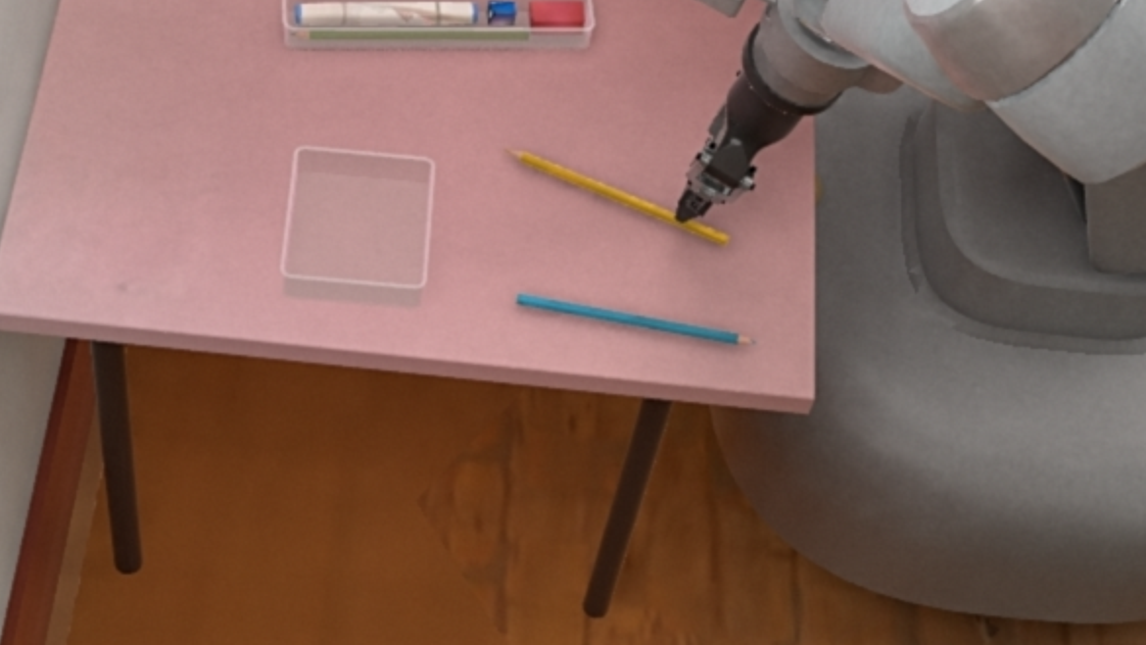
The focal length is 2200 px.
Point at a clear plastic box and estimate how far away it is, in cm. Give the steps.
Location: (353, 257)
Opposite edges: (286, 221), (430, 234)
Size in the image = √((430 - 286)² + (234 - 221)²) = 145 px
True size ≈ 9.8 cm
Depth = focal length × true size / size in the image = 2200 × 9.8 / 145 = 148.7 cm
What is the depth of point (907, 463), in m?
1.758
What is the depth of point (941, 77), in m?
1.067
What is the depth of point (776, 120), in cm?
138.4
